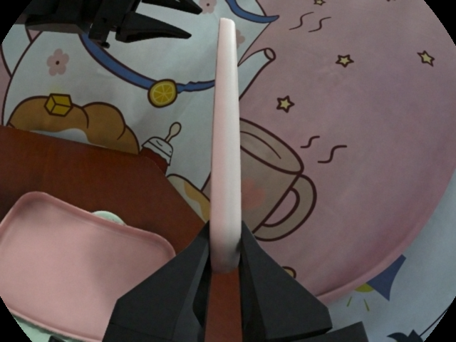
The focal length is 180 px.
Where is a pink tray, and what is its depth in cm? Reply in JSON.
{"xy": [229, 240], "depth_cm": 7.9}
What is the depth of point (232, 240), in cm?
8.0
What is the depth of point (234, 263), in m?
0.084
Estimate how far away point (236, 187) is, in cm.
8.7
